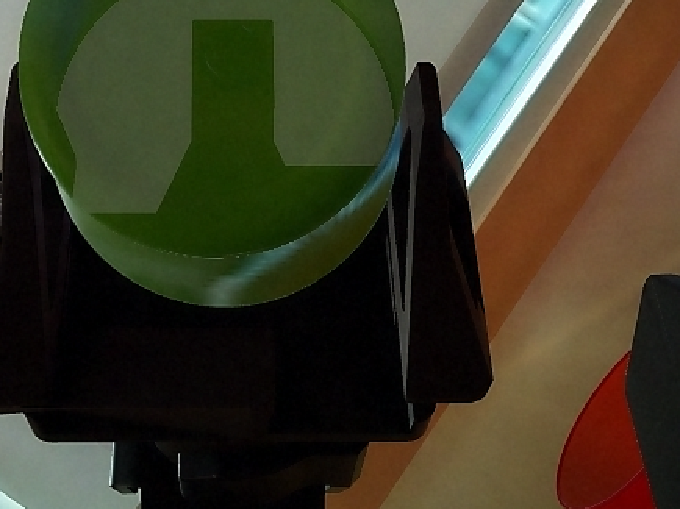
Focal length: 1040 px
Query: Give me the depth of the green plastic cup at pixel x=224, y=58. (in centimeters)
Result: approximately 14.3 centimeters
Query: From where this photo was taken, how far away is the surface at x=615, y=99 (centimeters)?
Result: approximately 96.0 centimeters
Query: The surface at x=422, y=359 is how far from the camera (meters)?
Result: approximately 0.233 meters
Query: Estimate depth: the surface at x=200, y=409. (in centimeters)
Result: approximately 24.5 centimeters
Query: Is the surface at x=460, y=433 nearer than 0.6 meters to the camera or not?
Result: no
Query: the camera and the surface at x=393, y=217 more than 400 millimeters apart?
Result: no
